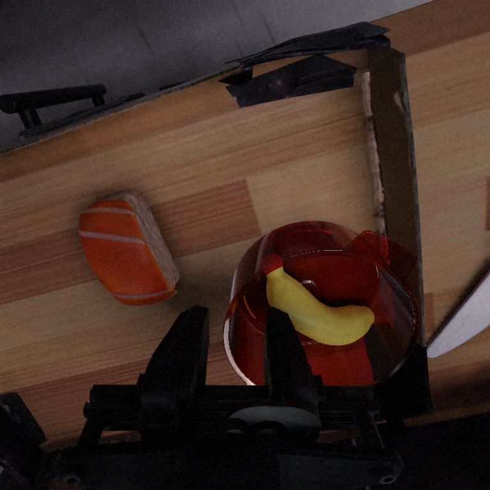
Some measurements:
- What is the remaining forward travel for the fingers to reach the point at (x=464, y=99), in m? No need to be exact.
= 0.03
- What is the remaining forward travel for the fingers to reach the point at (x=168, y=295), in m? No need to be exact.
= 0.01
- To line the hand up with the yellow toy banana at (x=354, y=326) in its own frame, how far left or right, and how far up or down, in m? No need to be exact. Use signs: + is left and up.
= [-0.06, -0.01]
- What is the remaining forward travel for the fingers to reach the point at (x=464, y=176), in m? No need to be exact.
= 0.03
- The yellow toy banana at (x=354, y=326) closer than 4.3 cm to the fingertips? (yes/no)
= no
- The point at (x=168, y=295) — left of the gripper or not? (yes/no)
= yes
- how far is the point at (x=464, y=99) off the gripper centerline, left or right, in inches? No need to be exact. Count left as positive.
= -4
